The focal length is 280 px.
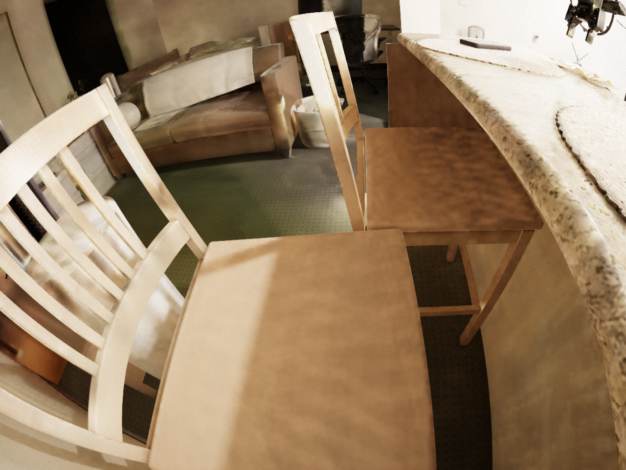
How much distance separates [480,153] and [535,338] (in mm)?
548

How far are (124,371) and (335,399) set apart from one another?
0.338 m

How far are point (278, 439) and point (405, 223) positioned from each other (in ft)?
1.499

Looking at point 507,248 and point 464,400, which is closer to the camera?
point 507,248

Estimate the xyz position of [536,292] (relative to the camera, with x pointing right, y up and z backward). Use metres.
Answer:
(0.618, -0.159, -0.603)

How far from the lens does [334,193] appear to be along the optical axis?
1750 mm

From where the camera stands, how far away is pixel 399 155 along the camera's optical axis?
0.744 metres

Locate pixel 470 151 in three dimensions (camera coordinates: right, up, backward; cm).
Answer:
(45.8, 24.4, -71.3)

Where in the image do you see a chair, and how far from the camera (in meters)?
[464, 202], 0.571 meters

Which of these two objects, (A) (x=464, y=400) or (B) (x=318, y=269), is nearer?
(B) (x=318, y=269)

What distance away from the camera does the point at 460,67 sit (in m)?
0.359

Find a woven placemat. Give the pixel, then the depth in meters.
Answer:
[528,65], 0.388 meters

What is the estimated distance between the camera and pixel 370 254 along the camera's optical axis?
51.9 cm

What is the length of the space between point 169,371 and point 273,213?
53.21 inches

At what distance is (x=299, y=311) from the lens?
45.7 cm

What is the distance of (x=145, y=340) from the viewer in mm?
598

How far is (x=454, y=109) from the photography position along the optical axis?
0.879 metres

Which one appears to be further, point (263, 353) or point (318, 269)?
point (318, 269)

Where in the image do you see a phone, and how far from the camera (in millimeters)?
(497, 44), 505 millimeters

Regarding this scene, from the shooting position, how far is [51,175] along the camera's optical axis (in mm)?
279
